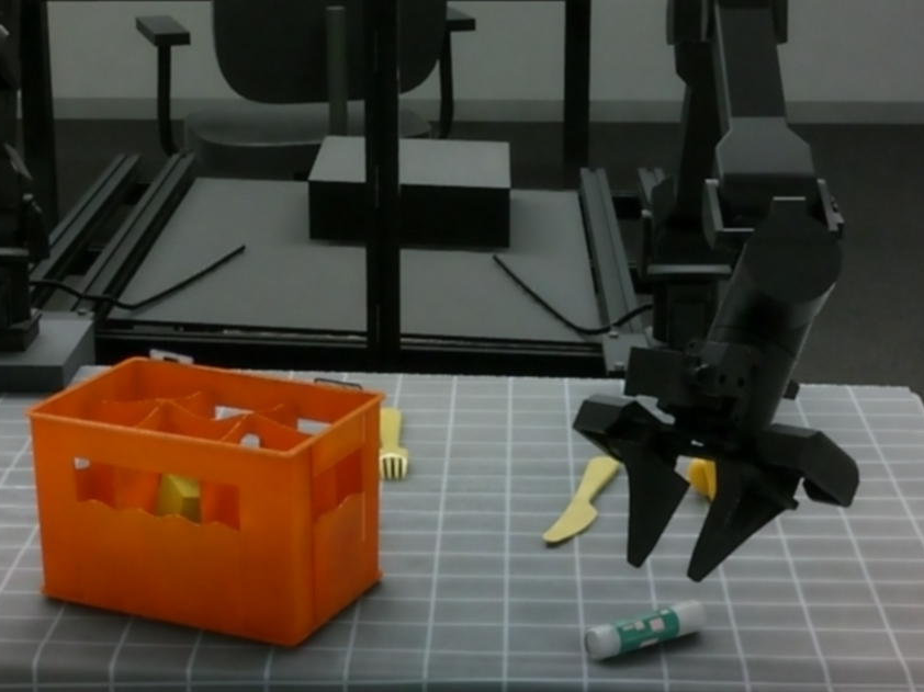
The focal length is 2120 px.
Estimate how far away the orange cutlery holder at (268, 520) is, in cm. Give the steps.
True size: about 22.6 cm
Edges: (34, 463), (378, 525)
Apparent size = sqrt((378 - 34)^2 + (525 - 463)^2) = 350 px
Depth = focal length * true size / apparent size = 2120 * 22.6 / 350 = 136.9 cm
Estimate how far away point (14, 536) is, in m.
1.498
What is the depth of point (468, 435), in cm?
169.4
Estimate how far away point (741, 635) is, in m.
1.320
